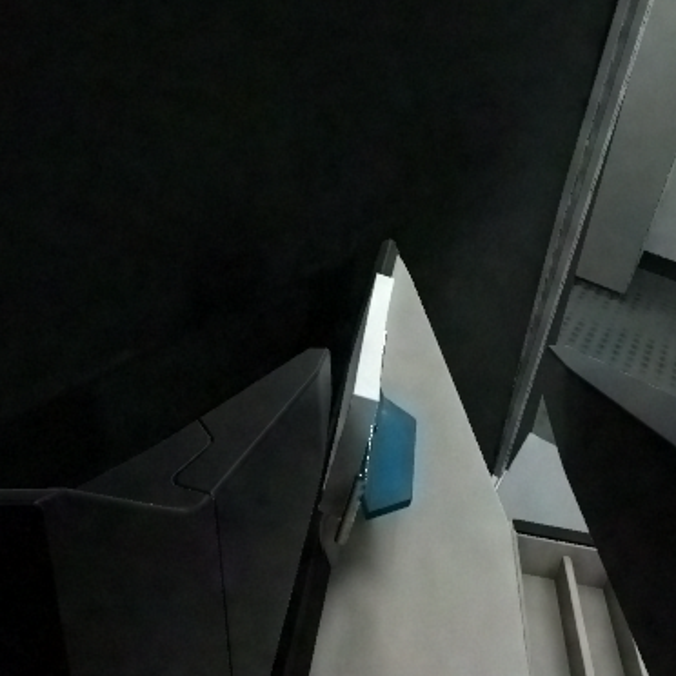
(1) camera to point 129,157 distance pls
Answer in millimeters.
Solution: 157
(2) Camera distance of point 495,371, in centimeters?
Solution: 56.7
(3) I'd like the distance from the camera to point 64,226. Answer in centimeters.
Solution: 15.5
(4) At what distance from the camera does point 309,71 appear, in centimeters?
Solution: 19.0
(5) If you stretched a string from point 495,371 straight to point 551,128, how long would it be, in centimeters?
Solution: 25.3
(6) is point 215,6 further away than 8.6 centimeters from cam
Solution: yes
